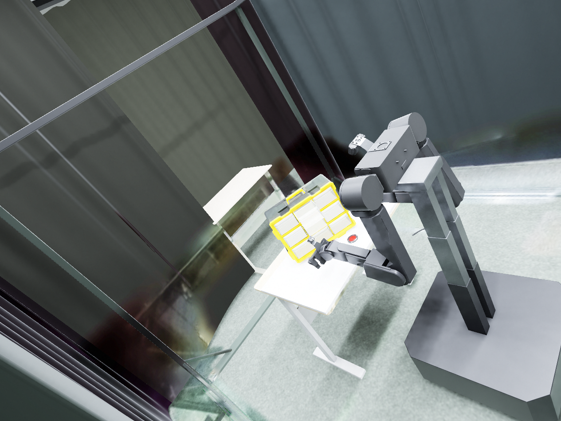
What's the range from the camera to the spot at pixel [367, 200]? Report lengths in metres. 1.12 meters.
Estimate the distance between the camera and the spot at pixel [555, 332]. Report lengths in metres. 1.40 meters.
what is distance between the spot at pixel [555, 332] and the spot at pixel [409, 343]
Report lengths in metres. 0.61 meters.
Tell me how far into the scene the spot at pixel [503, 295] sits, measured from the camera. Report lengths in metres. 1.64 meters.
Would you say the spot at pixel [456, 389] lies more than 2 meters from where the camera is? Reply YES or NO. NO.
